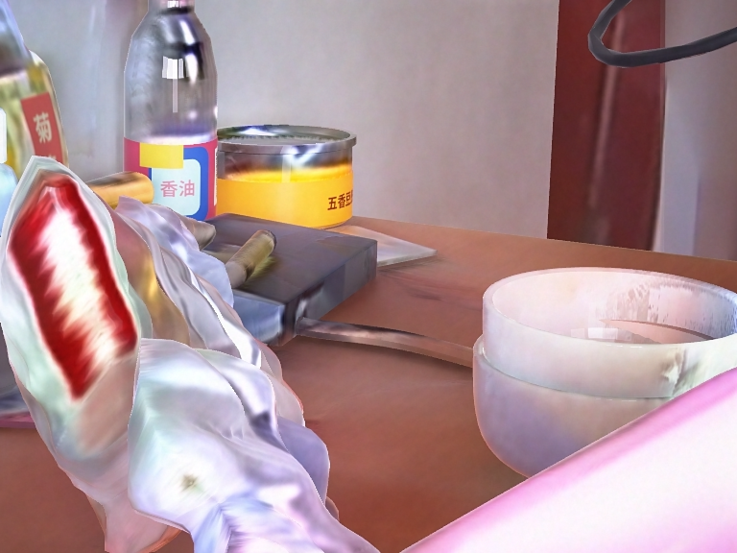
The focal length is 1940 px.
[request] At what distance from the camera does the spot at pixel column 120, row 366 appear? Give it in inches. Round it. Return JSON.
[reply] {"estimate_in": 23}
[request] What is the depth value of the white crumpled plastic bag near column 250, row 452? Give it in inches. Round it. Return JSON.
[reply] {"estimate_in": 22}
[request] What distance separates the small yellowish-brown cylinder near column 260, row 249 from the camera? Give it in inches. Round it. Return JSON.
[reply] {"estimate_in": 41}
